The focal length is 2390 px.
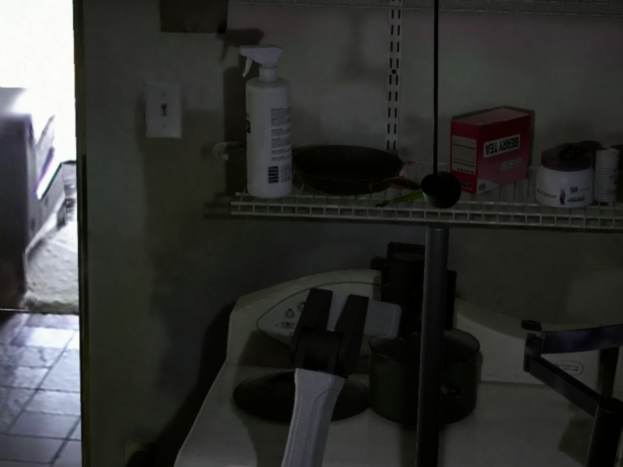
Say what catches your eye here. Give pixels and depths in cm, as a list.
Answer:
- black frying pan [380,174]: 437.6 cm
- white jar [577,194]: 419.4 cm
- red box [488,147]: 426.6 cm
- white spray bottle [266,140]: 421.0 cm

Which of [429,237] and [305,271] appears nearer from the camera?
[429,237]

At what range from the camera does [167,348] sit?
184.68 inches

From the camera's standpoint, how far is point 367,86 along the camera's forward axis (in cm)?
448.9

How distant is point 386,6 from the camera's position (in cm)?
410.4

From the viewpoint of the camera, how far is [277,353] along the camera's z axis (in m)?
4.311

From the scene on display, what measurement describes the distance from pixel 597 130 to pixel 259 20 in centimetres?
66.4

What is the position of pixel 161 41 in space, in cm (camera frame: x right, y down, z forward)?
(-28.4, -36.2, 450.2)

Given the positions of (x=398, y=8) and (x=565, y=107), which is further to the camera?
(x=565, y=107)

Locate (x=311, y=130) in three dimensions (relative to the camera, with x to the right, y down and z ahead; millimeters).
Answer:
(1, -195, 4526)

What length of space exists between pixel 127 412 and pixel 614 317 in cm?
98.0

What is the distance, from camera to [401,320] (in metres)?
3.814

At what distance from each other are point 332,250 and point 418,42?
0.442m

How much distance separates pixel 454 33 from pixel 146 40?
1.908ft

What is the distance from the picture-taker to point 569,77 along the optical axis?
4.441 meters

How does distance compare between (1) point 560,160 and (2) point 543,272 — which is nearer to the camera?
(1) point 560,160

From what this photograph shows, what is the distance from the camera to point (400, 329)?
3.812m

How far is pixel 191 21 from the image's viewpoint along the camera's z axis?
4470 mm
